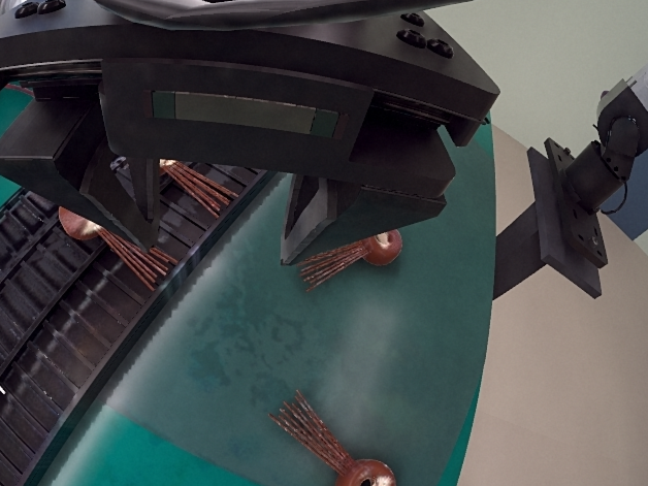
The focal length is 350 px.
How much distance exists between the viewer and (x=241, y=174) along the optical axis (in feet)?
0.784

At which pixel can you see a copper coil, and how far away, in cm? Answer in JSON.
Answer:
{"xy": [381, 246], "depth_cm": 23.5}

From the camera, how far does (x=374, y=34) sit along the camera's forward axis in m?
0.052

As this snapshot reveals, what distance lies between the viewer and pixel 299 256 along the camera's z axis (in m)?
0.119

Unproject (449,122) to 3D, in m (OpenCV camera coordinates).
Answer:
(0.025, -0.024, 0.063)

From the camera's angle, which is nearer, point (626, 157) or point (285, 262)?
point (285, 262)

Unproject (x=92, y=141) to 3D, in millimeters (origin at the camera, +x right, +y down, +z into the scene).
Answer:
(-56, -25, 68)

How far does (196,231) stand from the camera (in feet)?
0.670

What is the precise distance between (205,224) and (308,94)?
17.2cm

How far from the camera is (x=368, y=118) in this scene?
7.2 centimetres

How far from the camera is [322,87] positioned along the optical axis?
1.91 inches

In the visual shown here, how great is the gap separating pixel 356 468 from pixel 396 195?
0.153 m

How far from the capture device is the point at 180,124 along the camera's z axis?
5.1 cm

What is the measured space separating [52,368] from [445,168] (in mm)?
194

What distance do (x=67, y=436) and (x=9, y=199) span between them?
6.37 inches

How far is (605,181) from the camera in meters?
0.288

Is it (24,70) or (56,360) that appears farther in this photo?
(56,360)

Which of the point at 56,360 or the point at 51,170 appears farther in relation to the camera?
the point at 56,360
